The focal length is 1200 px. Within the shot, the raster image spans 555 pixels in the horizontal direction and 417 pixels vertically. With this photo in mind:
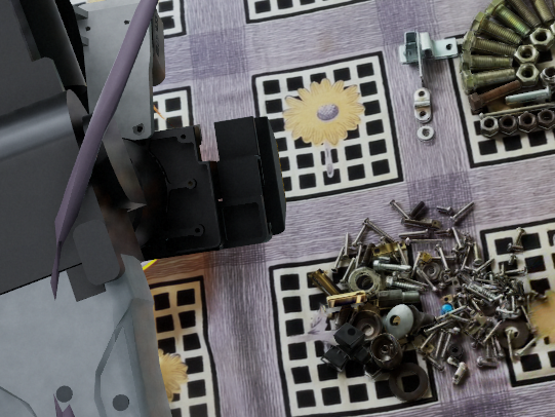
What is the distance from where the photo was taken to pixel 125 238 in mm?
425

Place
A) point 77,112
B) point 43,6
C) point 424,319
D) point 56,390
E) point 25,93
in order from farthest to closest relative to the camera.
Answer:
point 424,319 > point 43,6 > point 25,93 > point 77,112 > point 56,390

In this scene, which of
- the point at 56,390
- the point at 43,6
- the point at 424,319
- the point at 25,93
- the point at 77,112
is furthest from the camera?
the point at 424,319

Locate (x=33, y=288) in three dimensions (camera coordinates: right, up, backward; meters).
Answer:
(-0.080, -0.026, -0.395)

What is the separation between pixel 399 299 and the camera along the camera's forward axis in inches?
36.92

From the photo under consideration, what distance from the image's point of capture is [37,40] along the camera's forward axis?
0.481m

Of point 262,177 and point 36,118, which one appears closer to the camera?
point 36,118

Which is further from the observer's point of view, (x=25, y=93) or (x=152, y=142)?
(x=152, y=142)

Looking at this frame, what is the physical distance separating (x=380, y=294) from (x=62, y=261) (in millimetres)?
570

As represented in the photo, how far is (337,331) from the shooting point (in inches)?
36.53

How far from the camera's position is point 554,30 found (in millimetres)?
1027

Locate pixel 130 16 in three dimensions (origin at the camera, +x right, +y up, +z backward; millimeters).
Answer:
(-72, 94, -585)

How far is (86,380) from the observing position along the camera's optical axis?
39.0cm

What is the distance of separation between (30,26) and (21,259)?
0.409ft

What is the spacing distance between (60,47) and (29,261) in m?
0.126

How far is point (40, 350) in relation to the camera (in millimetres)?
393

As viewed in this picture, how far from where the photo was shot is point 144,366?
0.402m

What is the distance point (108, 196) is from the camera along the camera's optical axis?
0.421 m

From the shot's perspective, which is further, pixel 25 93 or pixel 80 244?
pixel 25 93

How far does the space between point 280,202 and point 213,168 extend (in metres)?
0.047

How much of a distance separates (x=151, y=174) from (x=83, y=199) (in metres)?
0.157

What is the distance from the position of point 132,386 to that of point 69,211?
6.1 cm

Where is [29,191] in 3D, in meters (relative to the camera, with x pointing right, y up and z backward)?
(-0.082, 0.006, -0.398)
